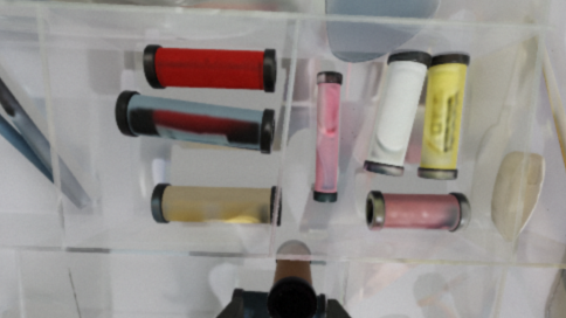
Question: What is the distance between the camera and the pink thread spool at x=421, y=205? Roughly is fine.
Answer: 6in.

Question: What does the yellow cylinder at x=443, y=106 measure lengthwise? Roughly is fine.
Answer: 2in.

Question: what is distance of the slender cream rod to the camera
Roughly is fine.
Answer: 5in.

